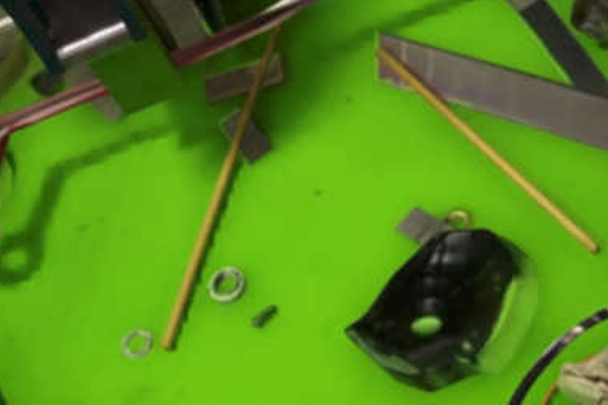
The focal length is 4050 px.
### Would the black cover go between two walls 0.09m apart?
Yes.

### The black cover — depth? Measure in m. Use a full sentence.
Relative to the camera, the black cover sits at a depth of 1.20m.

